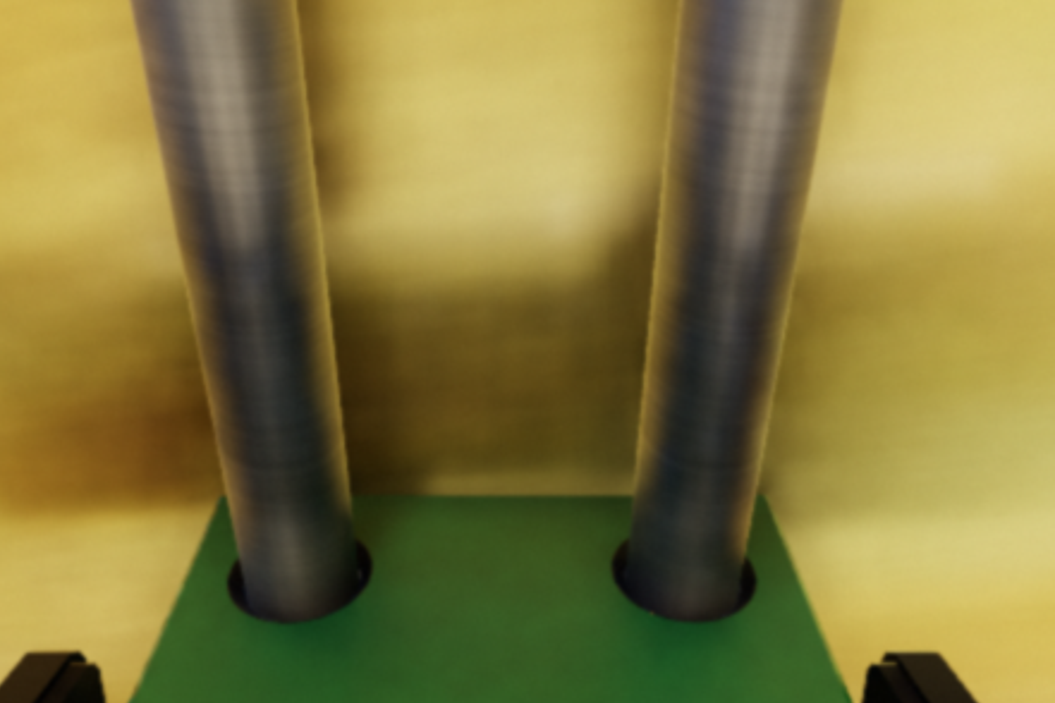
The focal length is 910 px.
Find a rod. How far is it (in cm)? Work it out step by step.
Location: (266, 328)
Edges: (191, 312), (327, 285)
Size in the image = √((327 - 191)² + (312 - 285)²) = 139 px
Actual size ≈ 1.4 cm
Distance from the camera = focal length × actual size / size in the image = 910 × 1.4 / 139 = 9.2 cm
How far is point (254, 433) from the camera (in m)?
0.10
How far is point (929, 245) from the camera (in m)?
0.11
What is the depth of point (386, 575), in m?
0.11
